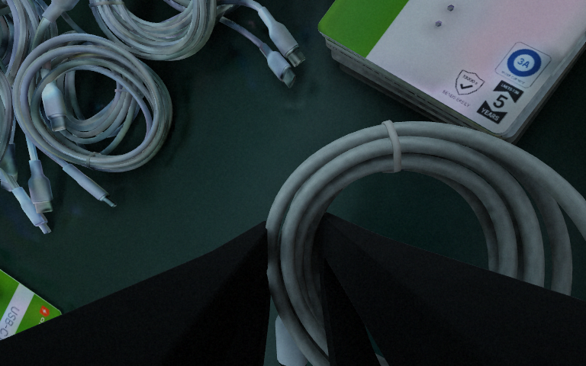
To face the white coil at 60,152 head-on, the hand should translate 14 cm to the left and 0 cm up.
